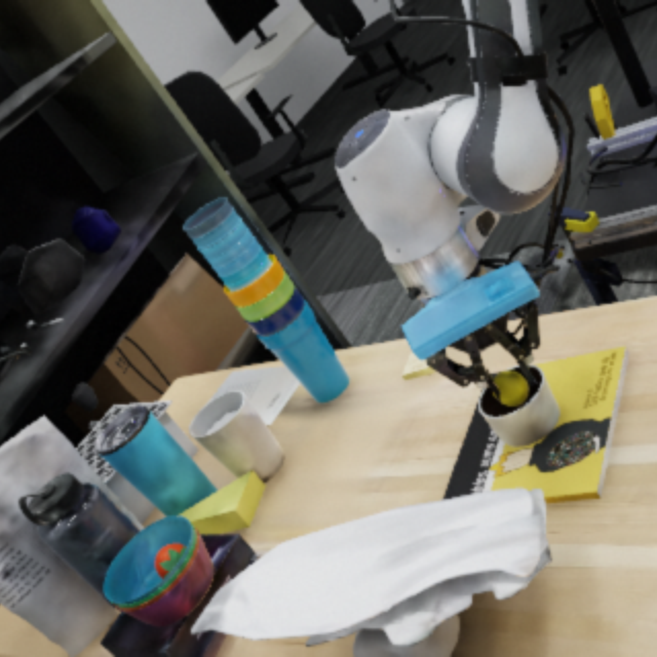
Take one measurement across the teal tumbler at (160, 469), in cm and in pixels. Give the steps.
Real span ≈ 16.7 cm
Edge pixels: (112, 421), (195, 504)
Apparent span = √((195 - 112)² + (504 - 421)²) = 117 px
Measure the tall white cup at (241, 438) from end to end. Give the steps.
Real span ≈ 14.2 cm
Edge pixels: (207, 404), (277, 474)
Apparent span = √((277 - 207)² + (474 - 404)²) = 99 px
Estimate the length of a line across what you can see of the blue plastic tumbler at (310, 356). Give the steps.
Real span ≈ 7.0 cm
Edge pixels: (290, 371), (329, 343)
Apparent span = √((329 - 290)² + (371 - 343)²) = 48 px
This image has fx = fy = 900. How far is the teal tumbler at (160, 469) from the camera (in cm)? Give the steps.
Distance from the camera = focal length × real span / apparent span = 900 × 16.7 / 117 = 128.5 cm
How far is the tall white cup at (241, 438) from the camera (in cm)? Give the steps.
Distance from the camera = focal length × real span / apparent span = 900 × 14.2 / 99 = 129.1 cm
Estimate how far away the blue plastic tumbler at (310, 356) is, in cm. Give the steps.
Distance from the camera = focal length × real span / apparent span = 900 × 7.0 / 48 = 131.2 cm
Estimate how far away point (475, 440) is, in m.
1.090
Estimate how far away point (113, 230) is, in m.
2.088
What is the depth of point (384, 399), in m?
1.288
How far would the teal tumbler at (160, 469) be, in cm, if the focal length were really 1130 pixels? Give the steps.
Distance from the camera = focal length × real span / apparent span = 1130 × 16.7 / 117 = 161.3 cm
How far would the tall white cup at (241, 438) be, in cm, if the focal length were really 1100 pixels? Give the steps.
Distance from the camera = focal length × real span / apparent span = 1100 × 14.2 / 99 = 157.8 cm
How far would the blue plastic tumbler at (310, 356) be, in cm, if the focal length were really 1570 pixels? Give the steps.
Distance from the camera = focal length × real span / apparent span = 1570 × 7.0 / 48 = 229.0 cm
